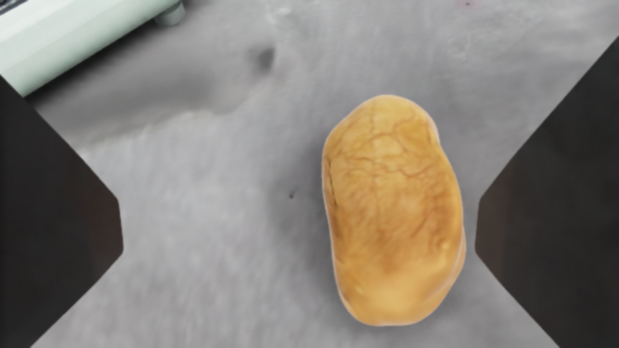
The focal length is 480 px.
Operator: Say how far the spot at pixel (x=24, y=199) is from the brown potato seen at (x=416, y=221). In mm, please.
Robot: About 117 mm
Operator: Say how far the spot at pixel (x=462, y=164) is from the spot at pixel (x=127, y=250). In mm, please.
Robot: About 162 mm
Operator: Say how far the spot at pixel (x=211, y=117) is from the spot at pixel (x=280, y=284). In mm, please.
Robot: About 107 mm
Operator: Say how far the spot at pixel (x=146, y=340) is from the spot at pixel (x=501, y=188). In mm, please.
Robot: About 166 mm
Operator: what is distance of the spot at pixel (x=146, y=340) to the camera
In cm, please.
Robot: About 20 cm
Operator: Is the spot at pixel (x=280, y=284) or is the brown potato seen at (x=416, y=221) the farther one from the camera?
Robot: The spot at pixel (x=280, y=284)
